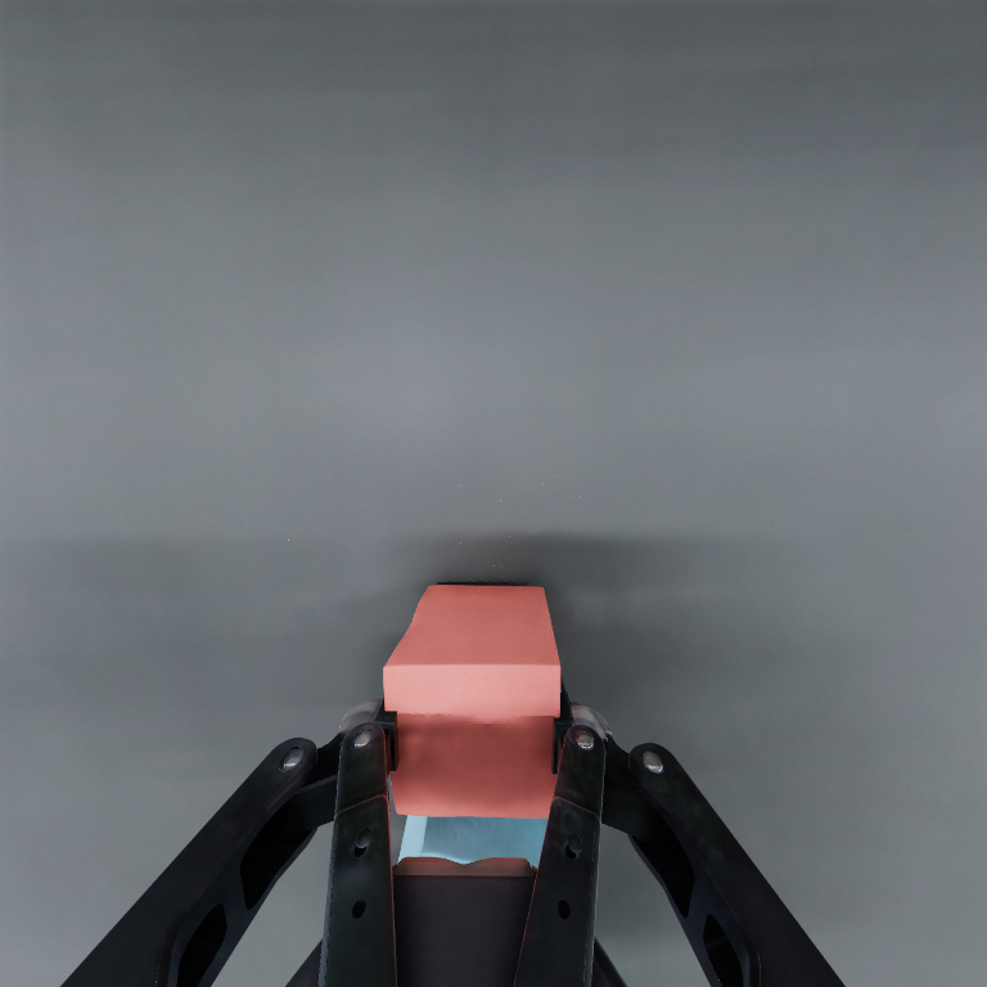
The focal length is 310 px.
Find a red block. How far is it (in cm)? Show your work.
Location: (459, 683)
Edges: (384, 701), (560, 701)
Span in pixels = 560 - 384 = 176 px
Real span: about 6.0 cm
Distance from the camera = focal length * real span / span in pixels = 310 * 6.0 / 176 = 10.6 cm
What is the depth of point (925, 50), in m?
0.118
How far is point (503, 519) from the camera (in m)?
0.155
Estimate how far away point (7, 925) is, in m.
0.215
